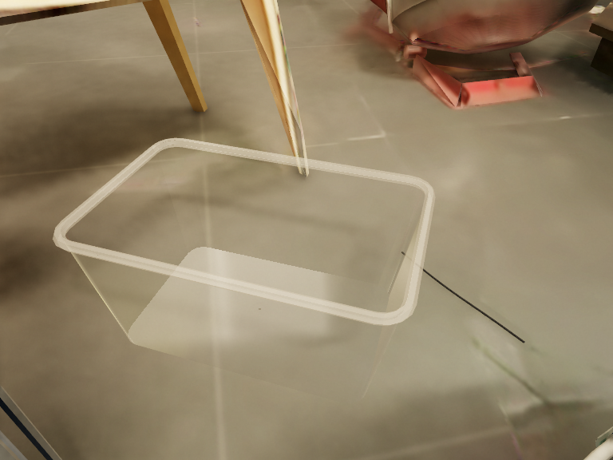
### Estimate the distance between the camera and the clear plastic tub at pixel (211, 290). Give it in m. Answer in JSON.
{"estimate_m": 0.386}

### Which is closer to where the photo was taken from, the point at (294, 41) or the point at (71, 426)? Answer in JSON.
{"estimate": "point at (71, 426)"}

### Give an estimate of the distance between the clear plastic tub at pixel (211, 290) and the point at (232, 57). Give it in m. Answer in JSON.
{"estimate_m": 1.054}

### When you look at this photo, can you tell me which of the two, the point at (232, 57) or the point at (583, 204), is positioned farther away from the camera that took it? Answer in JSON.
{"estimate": "point at (232, 57)"}

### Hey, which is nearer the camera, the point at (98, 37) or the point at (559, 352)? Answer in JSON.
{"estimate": "point at (559, 352)"}

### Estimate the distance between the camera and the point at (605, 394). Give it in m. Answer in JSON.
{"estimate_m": 0.474}

